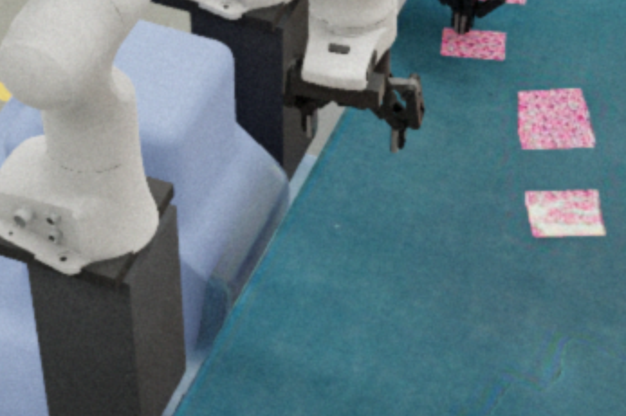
Estimate the pink strip @ column 567, row 107's real width, not how big it looks in the image. [feet]
0.3 feet
The pink strip @ column 567, row 107 is how far from the camera?
a) 36.5 feet b) 17.4 feet c) 8.3 feet
c)
